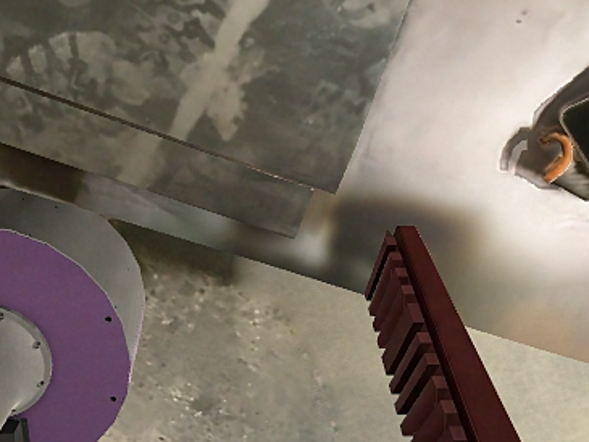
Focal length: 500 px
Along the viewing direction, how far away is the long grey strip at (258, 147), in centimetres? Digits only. 48.0
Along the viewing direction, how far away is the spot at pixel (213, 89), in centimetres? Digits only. 45.3
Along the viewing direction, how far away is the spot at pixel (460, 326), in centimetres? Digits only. 9.5
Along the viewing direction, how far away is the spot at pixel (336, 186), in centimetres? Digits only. 50.7
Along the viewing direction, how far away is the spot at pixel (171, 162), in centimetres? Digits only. 46.9
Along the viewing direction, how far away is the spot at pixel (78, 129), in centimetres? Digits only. 44.2
